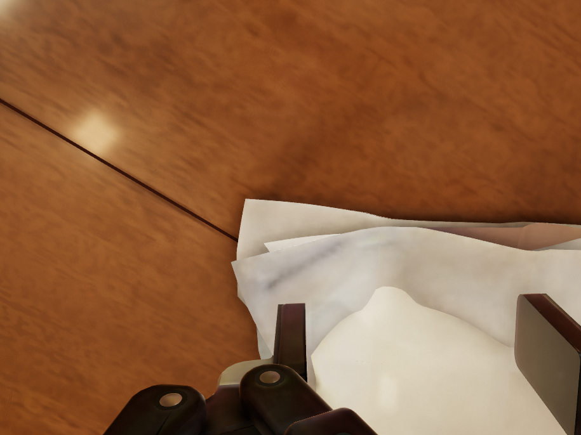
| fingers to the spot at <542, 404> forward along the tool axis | 1.6 cm |
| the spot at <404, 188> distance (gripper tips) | 5.3 cm |
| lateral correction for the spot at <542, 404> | right |
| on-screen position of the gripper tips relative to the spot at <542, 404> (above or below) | above |
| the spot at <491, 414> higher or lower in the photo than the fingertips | lower |
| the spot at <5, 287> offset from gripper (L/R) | 13.2 cm left |
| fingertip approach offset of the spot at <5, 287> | 4.3 cm |
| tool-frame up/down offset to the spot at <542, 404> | 3.7 cm down |
